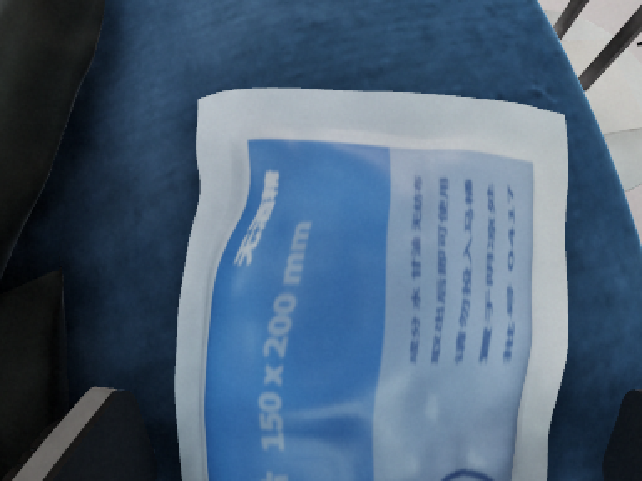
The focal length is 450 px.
distance from the surface at column 154, row 338 to the surface at column 198, row 2 ... 8cm
the surface at column 478, row 271 distance from lens ... 8cm
the surface at column 198, row 2 camera distance ... 10cm
the surface at column 2, row 124 depth ... 6cm
